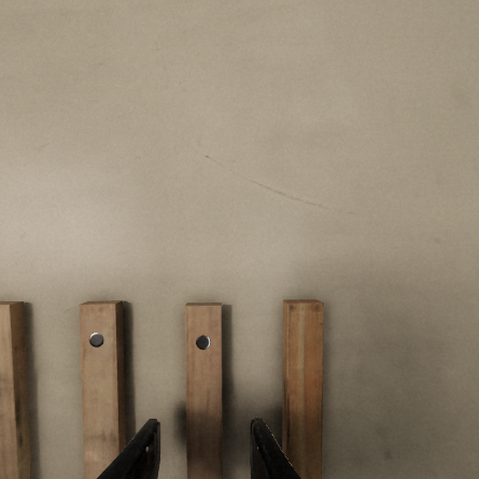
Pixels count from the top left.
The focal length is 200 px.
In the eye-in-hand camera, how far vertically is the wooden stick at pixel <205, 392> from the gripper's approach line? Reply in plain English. The gripper-frame vertical offset from the gripper line to the wooden stick at pixel <205, 392> comes out to 0.017 m up.
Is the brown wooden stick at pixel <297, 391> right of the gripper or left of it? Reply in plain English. To grasp the brown wooden stick at pixel <297, 391>, the jaws have to slide right.
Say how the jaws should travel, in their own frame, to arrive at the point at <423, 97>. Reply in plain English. In the end effector's own frame, reaching the point at <423, 97> takes a move of 0.109 m right, 0.163 m up and 0.012 m forward.
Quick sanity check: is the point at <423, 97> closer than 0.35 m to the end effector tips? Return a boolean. true
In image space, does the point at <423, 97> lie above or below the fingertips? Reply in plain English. In the camera image, the point at <423, 97> is above the fingertips.
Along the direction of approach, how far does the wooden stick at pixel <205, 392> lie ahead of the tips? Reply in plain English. The forward offset of the wooden stick at pixel <205, 392> from the gripper's fingertips along the approach axis is 0.005 m.
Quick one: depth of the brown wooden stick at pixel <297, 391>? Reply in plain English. In this image, the depth of the brown wooden stick at pixel <297, 391> is roughly 0.101 m.
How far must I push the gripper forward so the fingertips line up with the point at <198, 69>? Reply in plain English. The forward distance from the fingertips along the approach axis to the point at <198, 69> is 0.011 m.
